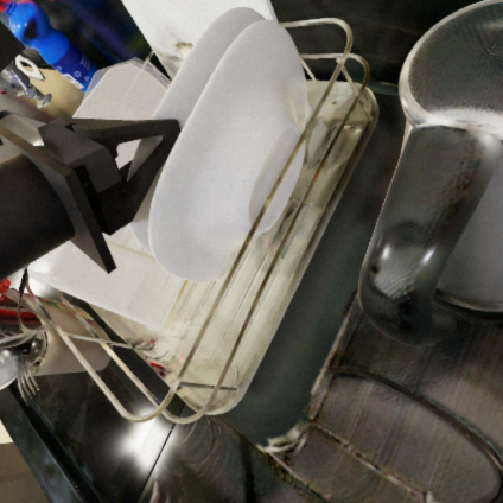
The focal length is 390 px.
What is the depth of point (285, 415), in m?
0.39
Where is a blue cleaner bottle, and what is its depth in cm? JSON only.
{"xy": [34, 19], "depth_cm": 64.1}
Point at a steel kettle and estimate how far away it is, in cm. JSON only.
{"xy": [495, 214], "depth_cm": 20.4}
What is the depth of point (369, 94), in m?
0.43
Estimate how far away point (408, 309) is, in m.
0.18
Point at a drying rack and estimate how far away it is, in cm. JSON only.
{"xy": [214, 332], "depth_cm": 43.3}
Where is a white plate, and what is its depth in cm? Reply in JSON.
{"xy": [220, 145], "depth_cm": 28.4}
